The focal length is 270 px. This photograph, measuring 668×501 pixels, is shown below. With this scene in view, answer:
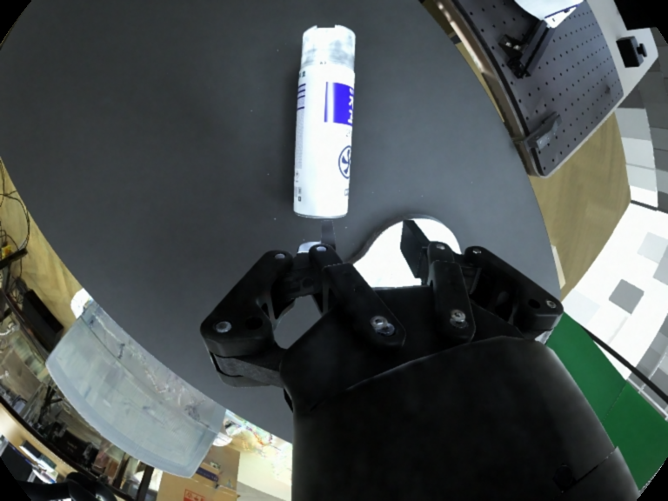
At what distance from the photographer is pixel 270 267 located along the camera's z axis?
10.9 cm

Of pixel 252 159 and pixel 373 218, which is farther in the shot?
pixel 373 218

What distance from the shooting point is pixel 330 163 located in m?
0.258

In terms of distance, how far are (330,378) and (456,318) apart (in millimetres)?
41

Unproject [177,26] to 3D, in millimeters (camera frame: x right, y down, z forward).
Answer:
(-203, -291, 223)

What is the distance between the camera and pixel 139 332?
0.354m

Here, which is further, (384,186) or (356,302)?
(384,186)

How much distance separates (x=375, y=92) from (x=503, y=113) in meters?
0.226

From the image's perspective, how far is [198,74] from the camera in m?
0.254

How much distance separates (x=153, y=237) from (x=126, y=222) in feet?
0.163

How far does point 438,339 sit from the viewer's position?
0.076m

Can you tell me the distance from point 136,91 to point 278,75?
195 millimetres

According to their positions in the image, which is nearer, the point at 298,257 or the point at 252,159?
the point at 298,257

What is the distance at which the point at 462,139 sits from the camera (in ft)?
1.067

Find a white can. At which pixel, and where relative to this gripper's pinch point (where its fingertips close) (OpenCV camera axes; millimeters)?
(326, 166), offset (-28, -71, 86)

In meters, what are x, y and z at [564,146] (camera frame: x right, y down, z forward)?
(0.409, -0.184, 0.331)

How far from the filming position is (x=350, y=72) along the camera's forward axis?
23.8 cm

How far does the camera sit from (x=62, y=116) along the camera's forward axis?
8.81 inches
